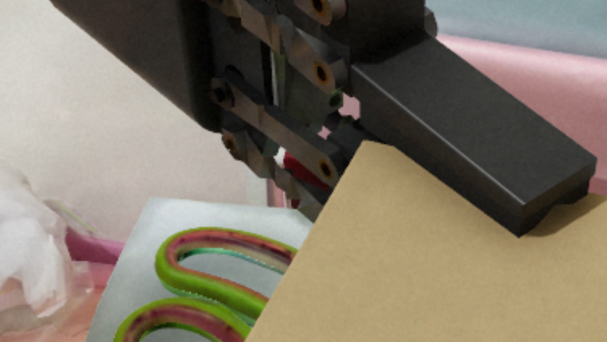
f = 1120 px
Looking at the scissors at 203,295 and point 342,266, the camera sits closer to point 342,266.
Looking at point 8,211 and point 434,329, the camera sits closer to point 434,329.
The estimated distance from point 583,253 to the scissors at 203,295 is 19.7 cm.
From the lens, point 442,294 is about 23.2 cm away.
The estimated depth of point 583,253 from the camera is 23.9 cm.
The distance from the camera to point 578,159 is 24.4 cm.
